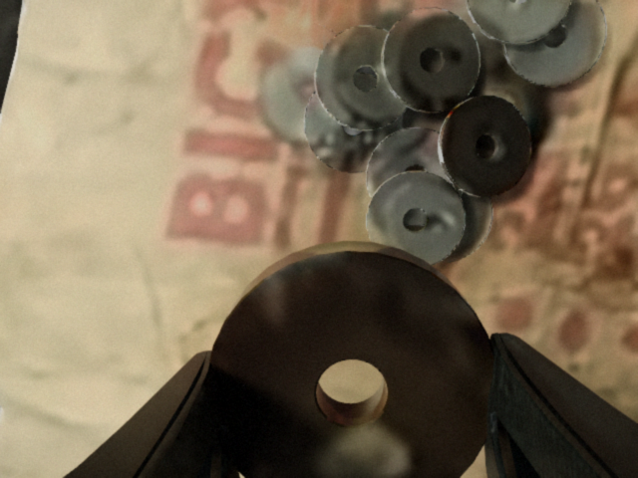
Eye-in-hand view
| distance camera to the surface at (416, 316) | 9.0 cm |
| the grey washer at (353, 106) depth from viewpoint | 16.7 cm |
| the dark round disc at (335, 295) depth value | 9.0 cm |
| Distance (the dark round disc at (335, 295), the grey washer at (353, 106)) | 9.0 cm |
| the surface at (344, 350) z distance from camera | 9.1 cm |
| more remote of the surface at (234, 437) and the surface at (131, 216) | the surface at (131, 216) |
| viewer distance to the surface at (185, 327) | 18.0 cm |
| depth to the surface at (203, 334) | 18.1 cm |
